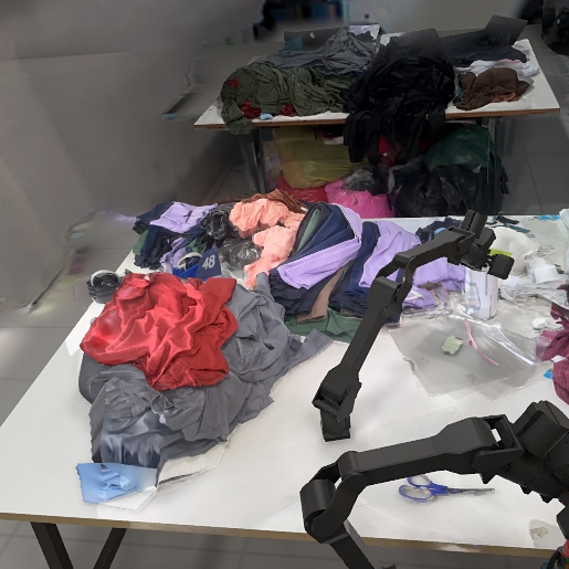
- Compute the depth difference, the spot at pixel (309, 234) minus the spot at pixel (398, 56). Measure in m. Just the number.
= -1.33
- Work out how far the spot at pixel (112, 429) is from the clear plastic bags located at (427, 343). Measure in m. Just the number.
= 0.87
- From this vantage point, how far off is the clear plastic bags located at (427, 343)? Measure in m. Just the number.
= 1.99
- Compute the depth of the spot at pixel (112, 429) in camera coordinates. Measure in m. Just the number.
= 1.71
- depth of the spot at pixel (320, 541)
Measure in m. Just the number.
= 1.07
